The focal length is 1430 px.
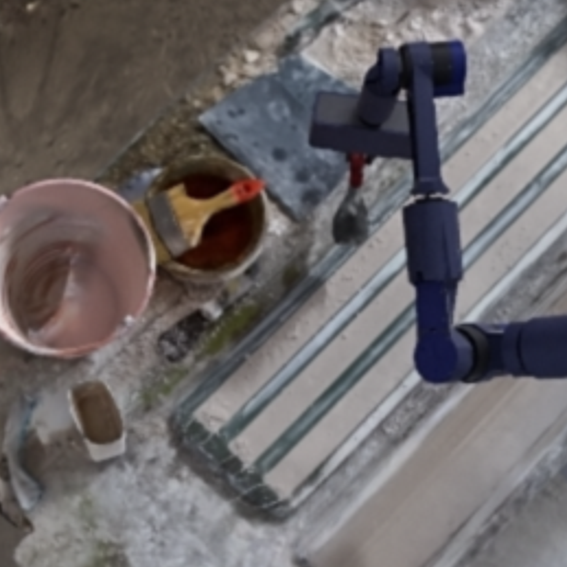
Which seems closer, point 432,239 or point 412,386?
point 432,239

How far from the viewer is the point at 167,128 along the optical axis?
2078 mm

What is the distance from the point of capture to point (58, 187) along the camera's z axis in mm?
1854

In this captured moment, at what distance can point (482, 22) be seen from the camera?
7.120ft

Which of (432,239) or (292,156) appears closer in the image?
(432,239)

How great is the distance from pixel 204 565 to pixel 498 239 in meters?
0.612

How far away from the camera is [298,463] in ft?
6.297

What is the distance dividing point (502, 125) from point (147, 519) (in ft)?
2.488

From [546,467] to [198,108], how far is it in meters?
0.705

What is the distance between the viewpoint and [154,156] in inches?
81.02

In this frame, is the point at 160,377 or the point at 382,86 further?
the point at 160,377

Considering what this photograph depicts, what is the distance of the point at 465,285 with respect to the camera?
6.612 ft

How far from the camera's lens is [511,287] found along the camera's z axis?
203.1cm

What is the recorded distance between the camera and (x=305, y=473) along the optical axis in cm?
191.8

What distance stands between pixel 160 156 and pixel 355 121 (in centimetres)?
34.4

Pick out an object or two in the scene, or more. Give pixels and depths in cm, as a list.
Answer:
- small hand scraper [344, 220]: 197.2 cm
- long beige-brown beam [408, 504]: 190.8 cm
- pink bucket [97, 263]: 198.8 cm

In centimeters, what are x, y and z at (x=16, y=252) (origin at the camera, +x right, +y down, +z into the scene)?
(-36.2, -4.2, 192.6)

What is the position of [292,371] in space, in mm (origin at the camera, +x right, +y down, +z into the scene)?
(12, 119, 1957)
